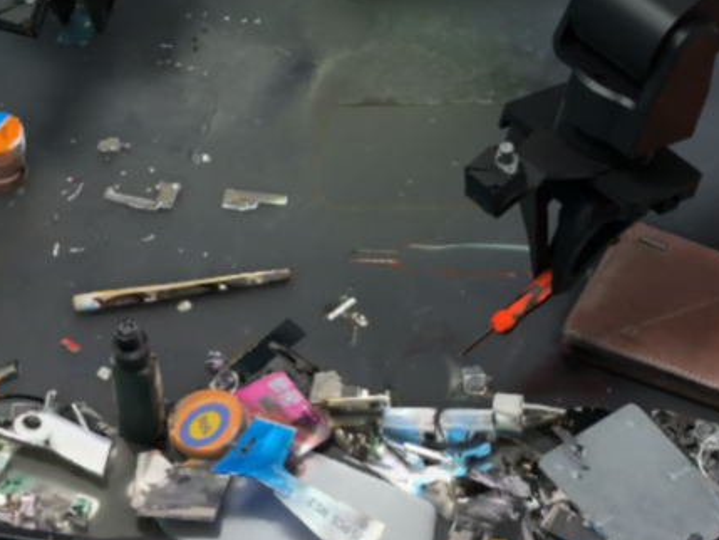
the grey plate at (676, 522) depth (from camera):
2.12 metres
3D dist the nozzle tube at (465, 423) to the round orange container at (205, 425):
0.15 metres
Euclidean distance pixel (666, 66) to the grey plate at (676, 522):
0.27 metres
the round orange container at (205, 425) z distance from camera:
2.16 metres
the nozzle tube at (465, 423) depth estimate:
2.17 metres
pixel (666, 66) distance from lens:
2.03 metres
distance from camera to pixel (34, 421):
2.18 metres
